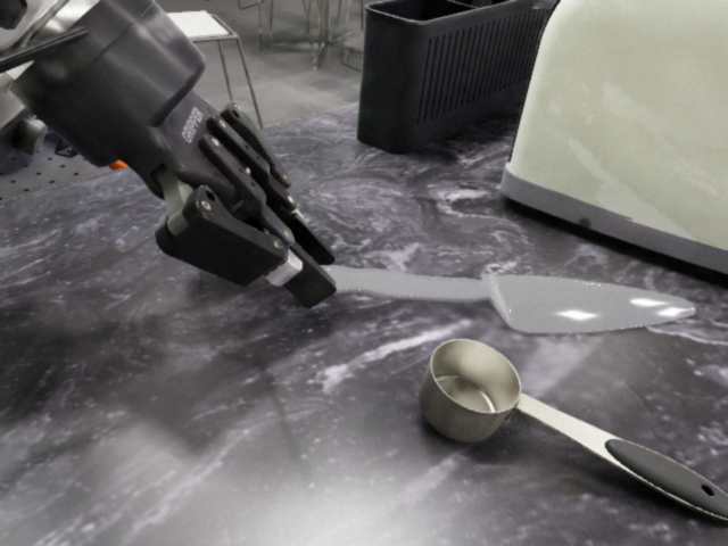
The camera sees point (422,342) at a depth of 0.351 m.
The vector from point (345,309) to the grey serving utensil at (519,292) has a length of 0.106 m.
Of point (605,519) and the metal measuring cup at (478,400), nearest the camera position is point (605,519).
